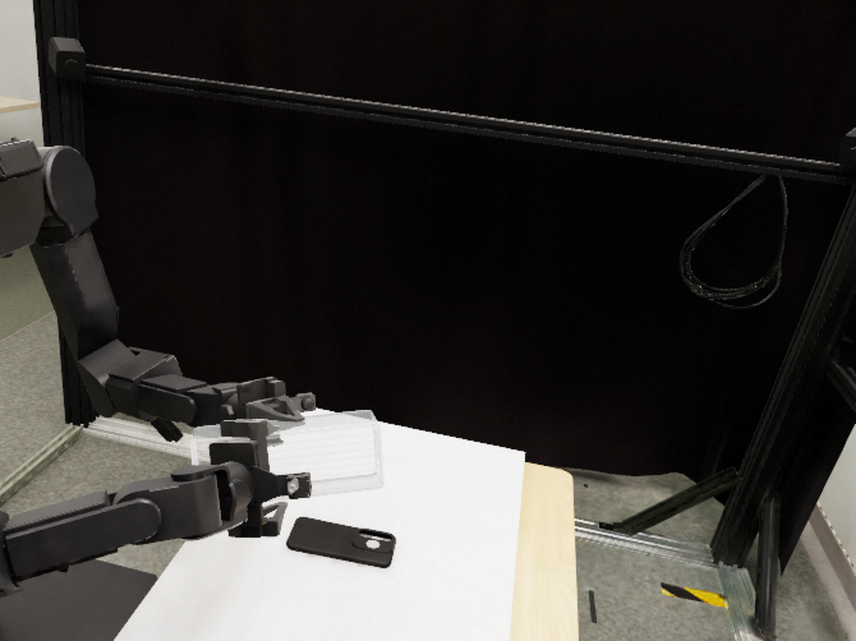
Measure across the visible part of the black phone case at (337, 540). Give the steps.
Real size ≈ 16.4 cm
Edge pixels: (290, 531), (393, 551)
Size in the image = sqrt((393 - 290)^2 + (551 - 531)^2) = 105 px
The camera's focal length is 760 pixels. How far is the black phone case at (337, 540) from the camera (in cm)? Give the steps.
Distance = focal length * real size / size in the image = 760 * 16.4 / 105 = 118.7 cm
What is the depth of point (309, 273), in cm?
230.5
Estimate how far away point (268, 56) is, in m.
2.03
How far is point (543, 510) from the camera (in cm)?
136.6
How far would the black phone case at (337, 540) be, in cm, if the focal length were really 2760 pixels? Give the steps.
Distance = focal length * real size / size in the image = 2760 * 16.4 / 105 = 431.1 cm
